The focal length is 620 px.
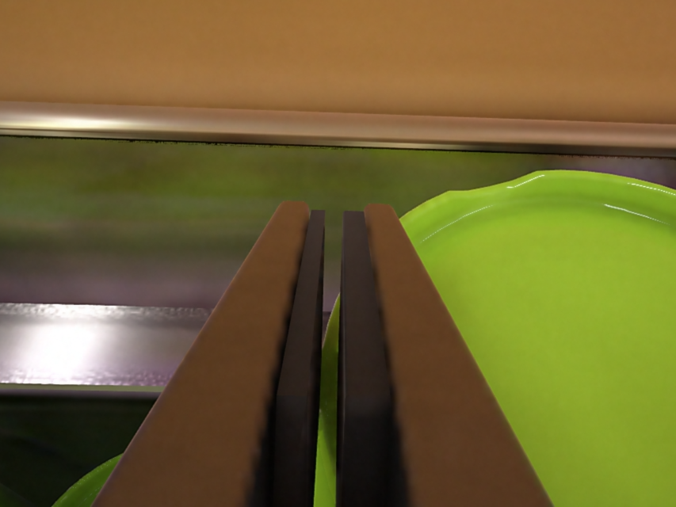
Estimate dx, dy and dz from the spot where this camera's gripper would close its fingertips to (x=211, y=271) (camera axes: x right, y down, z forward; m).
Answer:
(-0.048, 0.000, 0.145)

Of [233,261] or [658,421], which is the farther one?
[233,261]

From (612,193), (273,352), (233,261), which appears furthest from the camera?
(233,261)

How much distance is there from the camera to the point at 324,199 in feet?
0.680

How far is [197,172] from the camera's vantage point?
0.200 meters

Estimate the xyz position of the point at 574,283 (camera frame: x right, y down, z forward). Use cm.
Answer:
(4.1, 0.5, 10.5)

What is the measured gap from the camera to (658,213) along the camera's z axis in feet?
0.395

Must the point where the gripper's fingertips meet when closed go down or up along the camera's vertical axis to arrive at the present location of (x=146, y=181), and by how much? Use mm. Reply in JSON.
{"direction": "up", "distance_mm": 31}

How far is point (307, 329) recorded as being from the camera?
5.1 cm

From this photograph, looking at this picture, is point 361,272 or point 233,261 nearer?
point 361,272

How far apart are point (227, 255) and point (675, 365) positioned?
166 millimetres

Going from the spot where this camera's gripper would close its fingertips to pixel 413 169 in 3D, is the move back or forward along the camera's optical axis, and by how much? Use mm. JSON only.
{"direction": "forward", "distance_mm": 103}

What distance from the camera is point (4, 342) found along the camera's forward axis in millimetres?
245

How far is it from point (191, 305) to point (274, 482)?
222 millimetres

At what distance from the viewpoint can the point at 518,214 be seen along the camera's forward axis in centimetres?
12.2

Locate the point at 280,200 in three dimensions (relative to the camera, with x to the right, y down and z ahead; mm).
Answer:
(-19, -18, 208)

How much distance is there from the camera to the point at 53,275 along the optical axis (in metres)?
0.242

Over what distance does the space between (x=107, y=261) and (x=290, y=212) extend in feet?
0.568

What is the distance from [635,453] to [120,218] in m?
0.181

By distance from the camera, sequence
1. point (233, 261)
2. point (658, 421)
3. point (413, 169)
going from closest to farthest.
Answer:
point (658, 421), point (413, 169), point (233, 261)

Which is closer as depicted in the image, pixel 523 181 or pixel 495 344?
pixel 495 344

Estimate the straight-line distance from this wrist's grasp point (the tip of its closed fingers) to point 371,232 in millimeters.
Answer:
21

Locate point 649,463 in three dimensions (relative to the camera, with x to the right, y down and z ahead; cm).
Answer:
(4.4, 2.9, 8.5)

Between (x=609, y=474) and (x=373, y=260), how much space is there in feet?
0.159

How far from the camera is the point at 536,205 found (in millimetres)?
123

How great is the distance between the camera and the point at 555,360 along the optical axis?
0.314 feet
